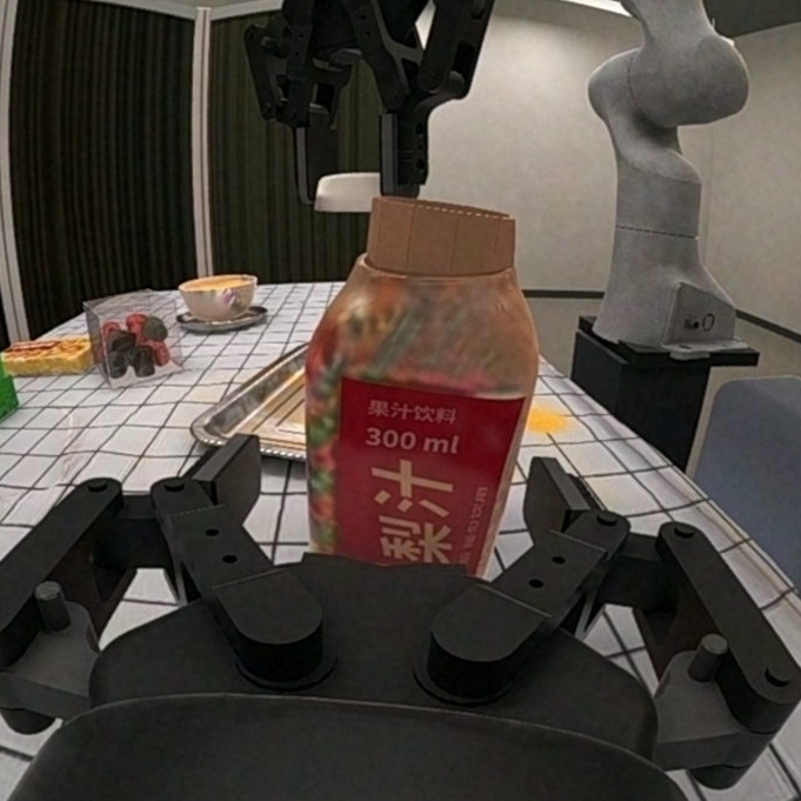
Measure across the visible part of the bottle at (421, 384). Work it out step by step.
Real span ≈ 5.5 cm
Endpoints: (304, 365), (531, 403)
Apparent span = √((531 − 304)² + (403 − 365)²) = 230 px
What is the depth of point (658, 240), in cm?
51.3
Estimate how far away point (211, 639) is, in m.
0.062
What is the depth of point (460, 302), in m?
0.104
